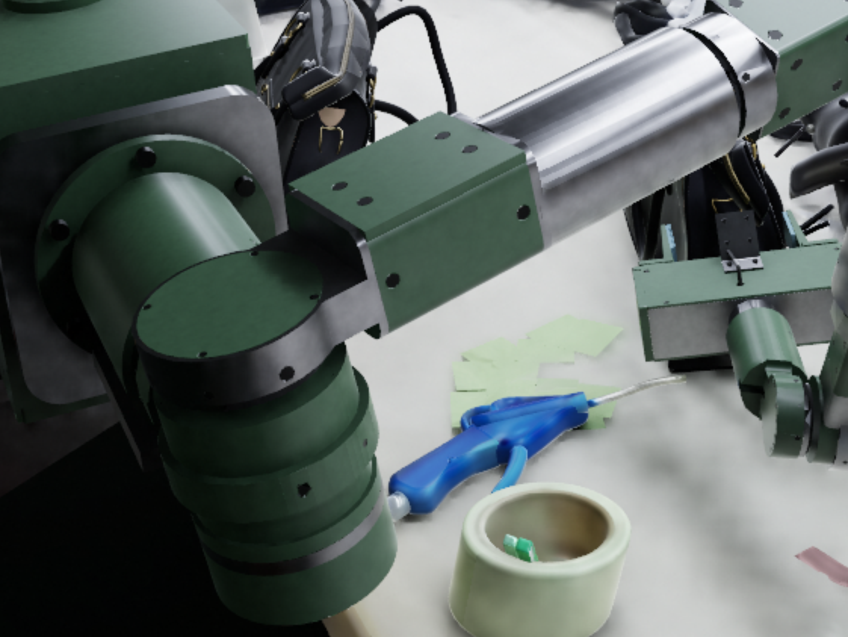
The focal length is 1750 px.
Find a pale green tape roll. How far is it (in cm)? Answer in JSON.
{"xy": [581, 595], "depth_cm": 109.4}
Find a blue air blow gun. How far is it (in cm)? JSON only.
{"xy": [495, 430], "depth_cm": 130.8}
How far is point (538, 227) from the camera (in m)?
0.751
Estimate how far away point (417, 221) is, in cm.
71.9
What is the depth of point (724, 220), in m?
1.254
